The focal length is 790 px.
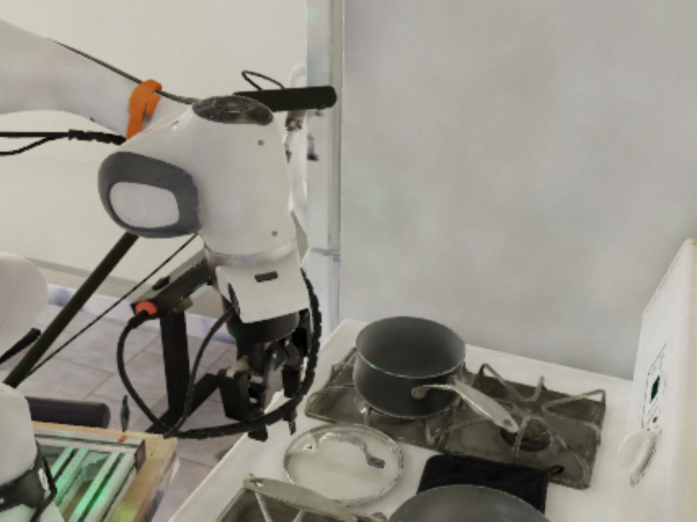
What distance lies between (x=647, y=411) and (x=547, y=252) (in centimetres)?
43.3

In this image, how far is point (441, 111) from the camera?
129.0 centimetres

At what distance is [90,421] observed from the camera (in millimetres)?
1386

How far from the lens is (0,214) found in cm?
234.4

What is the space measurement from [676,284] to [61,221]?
5.819ft

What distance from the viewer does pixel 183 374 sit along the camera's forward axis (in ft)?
8.621

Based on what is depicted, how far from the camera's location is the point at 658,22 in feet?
3.650

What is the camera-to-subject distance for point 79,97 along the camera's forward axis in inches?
32.25

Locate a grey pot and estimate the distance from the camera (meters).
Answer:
(400,372), 1.268 meters

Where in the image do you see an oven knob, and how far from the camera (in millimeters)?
(642, 446), 820 millimeters

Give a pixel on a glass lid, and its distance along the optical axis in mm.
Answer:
(315, 454), 1122 mm

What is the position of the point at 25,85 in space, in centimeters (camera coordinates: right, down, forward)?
(-31.5, -17.1, 77.8)

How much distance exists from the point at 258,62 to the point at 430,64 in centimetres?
144.9

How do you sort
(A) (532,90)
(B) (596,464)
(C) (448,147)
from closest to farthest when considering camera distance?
(B) (596,464)
(A) (532,90)
(C) (448,147)

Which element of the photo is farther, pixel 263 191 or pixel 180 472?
pixel 180 472

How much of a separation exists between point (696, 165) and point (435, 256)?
1.486 ft

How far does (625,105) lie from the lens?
1174mm

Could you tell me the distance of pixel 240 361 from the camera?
78.6 centimetres

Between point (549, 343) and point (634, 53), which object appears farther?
point (549, 343)

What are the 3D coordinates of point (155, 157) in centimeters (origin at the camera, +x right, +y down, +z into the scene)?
(-17.2, -9.3, 71.1)
